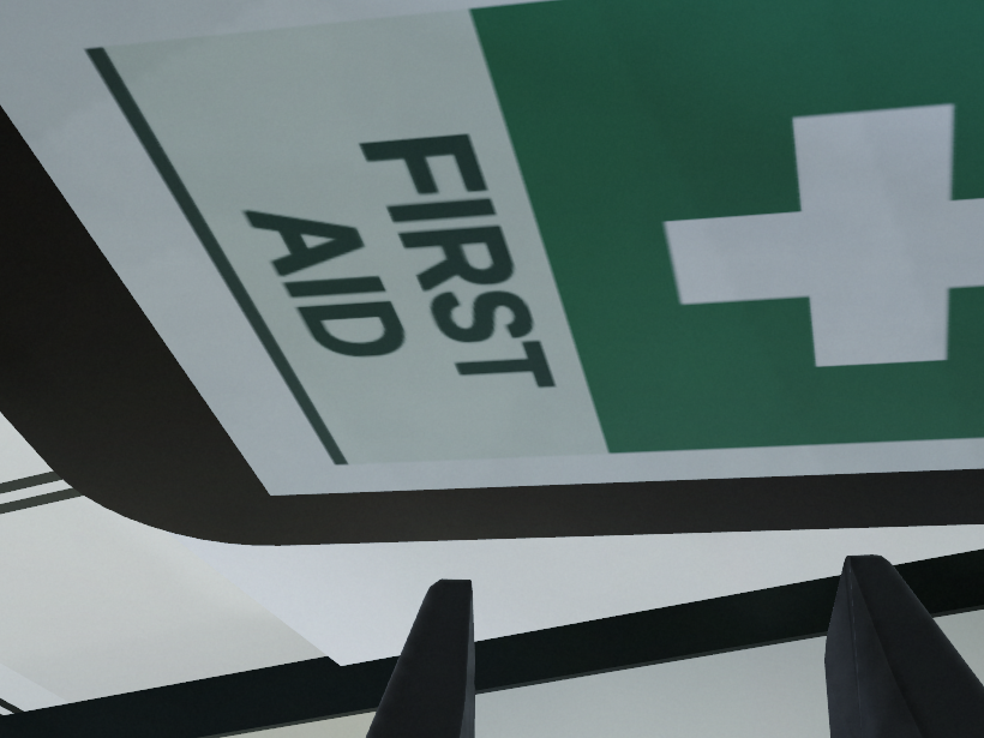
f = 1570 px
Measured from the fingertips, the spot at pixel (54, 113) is 83 mm away.
